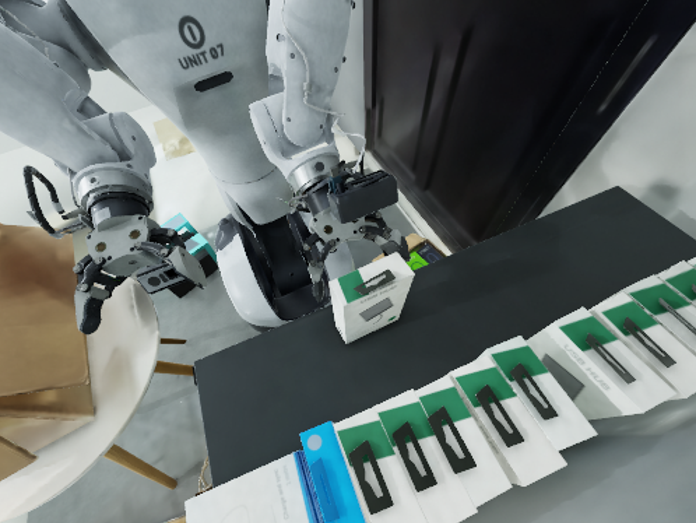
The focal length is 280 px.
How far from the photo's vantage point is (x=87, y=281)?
0.942 ft

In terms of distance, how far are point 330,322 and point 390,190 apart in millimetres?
279

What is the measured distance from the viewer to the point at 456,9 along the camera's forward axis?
103.1 cm

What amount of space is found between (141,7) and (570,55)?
0.932 metres

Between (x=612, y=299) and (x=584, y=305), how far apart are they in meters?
0.194

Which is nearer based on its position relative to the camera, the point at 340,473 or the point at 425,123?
the point at 340,473

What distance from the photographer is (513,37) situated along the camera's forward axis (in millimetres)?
894

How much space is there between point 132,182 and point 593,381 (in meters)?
0.565

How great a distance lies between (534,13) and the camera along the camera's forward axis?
82.3 cm

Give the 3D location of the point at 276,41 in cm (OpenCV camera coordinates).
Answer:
(-8.3, -24.2, 32.7)

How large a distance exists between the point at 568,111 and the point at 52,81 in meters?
1.073

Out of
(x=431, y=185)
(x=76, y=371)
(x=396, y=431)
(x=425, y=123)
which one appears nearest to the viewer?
(x=396, y=431)

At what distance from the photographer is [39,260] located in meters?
0.633

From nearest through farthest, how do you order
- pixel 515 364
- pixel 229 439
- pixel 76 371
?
1. pixel 515 364
2. pixel 229 439
3. pixel 76 371

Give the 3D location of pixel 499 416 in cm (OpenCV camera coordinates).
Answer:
(14.3, 15.0, 27.2)

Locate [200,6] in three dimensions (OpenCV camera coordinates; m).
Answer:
(-0.217, -0.364, 0.419)

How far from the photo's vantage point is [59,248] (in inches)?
26.78

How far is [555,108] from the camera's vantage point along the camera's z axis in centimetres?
86.3

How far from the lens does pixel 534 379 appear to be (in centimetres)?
28.9

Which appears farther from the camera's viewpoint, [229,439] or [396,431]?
[229,439]

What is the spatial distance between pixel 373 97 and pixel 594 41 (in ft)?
3.865

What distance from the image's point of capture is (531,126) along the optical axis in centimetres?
94.5

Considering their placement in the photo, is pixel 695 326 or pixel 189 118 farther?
pixel 189 118
